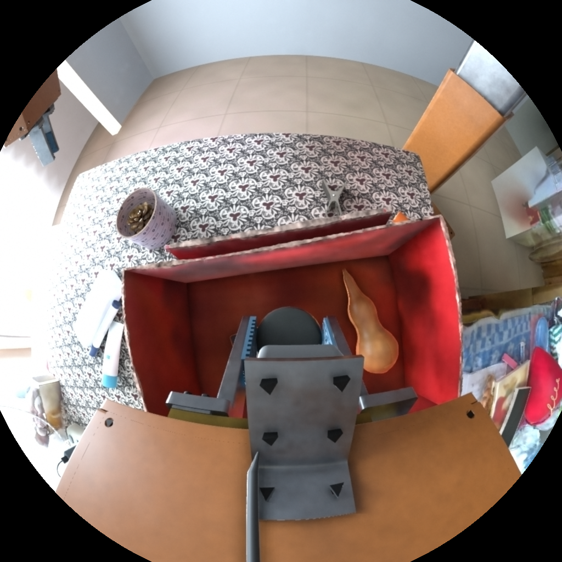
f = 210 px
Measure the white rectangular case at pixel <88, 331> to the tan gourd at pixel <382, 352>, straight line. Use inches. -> 17.0
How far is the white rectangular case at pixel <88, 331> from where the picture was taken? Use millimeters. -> 245
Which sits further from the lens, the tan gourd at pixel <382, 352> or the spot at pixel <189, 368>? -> spot at pixel <189, 368>
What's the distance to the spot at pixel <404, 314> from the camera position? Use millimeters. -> 237
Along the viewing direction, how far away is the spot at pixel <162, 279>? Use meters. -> 0.217
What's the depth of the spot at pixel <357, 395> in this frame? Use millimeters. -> 44
